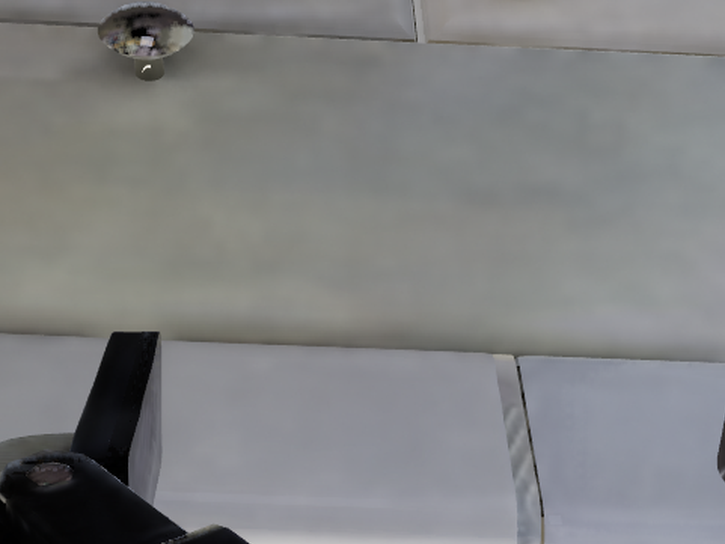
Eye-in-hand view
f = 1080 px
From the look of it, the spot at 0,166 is 12.9 inches from the camera.
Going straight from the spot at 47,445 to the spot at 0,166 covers 8.6 inches.
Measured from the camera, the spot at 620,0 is 16.8 inches away.
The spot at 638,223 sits 13.2 inches from the camera.
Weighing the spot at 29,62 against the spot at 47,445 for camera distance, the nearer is the spot at 47,445.
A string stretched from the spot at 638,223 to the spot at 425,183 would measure 2.6 inches.
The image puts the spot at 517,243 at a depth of 12.8 inches.
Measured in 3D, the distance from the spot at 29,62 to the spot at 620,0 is 8.9 inches.
